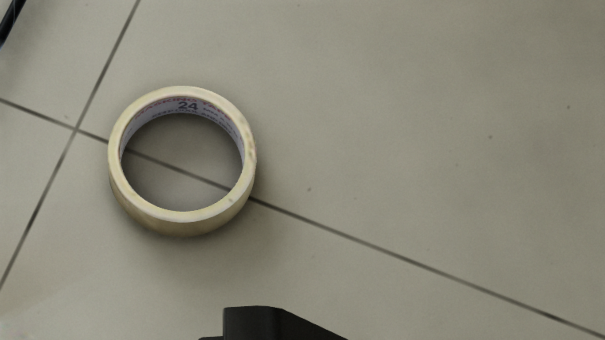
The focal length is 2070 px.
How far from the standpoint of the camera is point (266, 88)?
1.319 metres

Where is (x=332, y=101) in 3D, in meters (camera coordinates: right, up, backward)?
(0.019, 0.044, -1.319)

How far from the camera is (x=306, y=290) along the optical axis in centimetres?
126.9

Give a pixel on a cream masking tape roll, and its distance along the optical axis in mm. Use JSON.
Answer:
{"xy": [181, 220], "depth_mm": 1253}

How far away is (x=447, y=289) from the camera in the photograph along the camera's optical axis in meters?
1.275

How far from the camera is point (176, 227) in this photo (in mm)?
1260

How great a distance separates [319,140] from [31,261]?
197 mm

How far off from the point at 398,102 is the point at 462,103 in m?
0.042

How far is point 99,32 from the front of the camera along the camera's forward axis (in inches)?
52.20

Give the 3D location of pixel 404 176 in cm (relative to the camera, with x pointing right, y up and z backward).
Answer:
(6.4, -0.4, -130.3)

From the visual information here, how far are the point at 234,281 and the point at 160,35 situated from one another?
0.571 feet

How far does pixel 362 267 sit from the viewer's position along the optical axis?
1.277 metres

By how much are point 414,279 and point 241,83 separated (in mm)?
169

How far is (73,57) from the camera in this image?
1.318 meters

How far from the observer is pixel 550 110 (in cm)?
132.8
